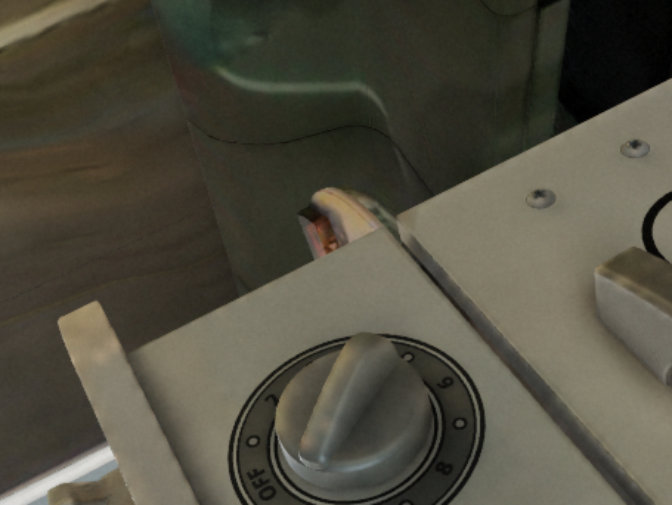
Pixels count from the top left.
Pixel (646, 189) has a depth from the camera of 0.292m.
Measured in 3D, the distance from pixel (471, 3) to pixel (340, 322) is 1.687m.
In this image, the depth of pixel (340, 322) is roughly 0.282m.
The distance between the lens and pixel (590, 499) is 0.231m.
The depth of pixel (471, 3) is 1.893m.
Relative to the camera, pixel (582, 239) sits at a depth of 0.283m.
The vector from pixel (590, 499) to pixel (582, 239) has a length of 0.077m.
